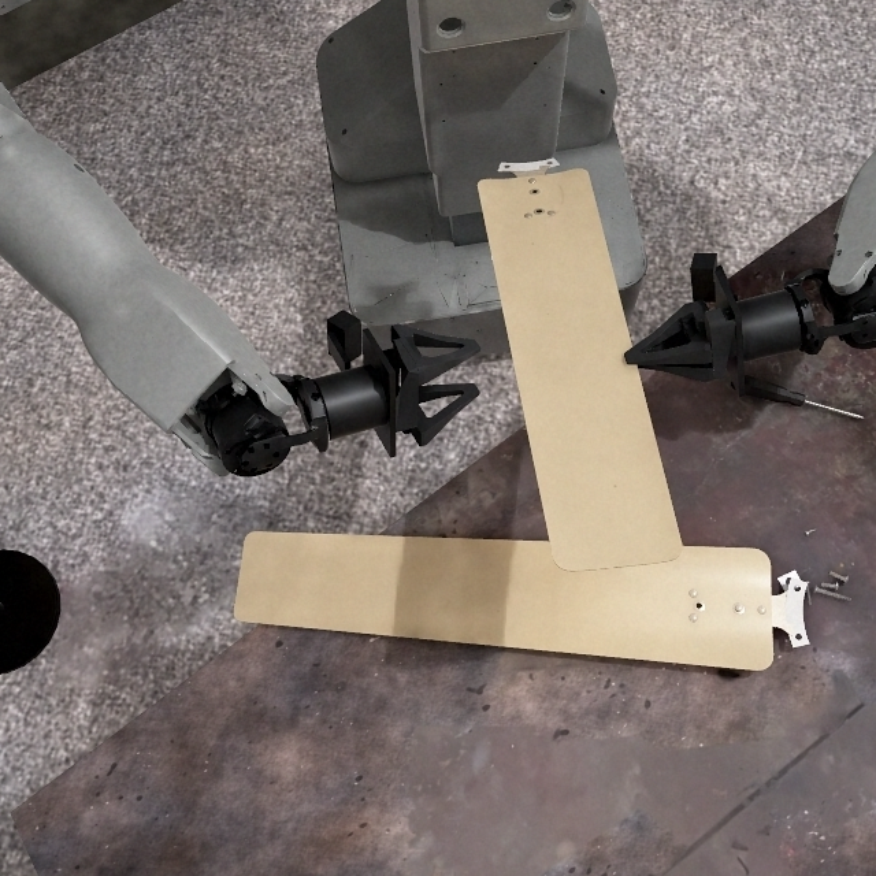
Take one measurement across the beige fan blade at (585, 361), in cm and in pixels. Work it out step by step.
True span ≈ 10.5 cm
Endpoints: (516, 376), (623, 354)
Span in pixels = √((623 − 516)² + (376 − 354)²) = 109 px
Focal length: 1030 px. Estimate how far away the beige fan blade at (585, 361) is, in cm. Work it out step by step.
Distance = focal length × true span / span in pixels = 1030 × 10.5 / 109 = 99.2 cm
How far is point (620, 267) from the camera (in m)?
1.70
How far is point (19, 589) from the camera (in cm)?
181.1
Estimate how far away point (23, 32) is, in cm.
221.2
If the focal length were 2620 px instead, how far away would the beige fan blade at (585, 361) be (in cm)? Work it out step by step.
Distance = focal length × true span / span in pixels = 2620 × 10.5 / 109 = 252.4 cm
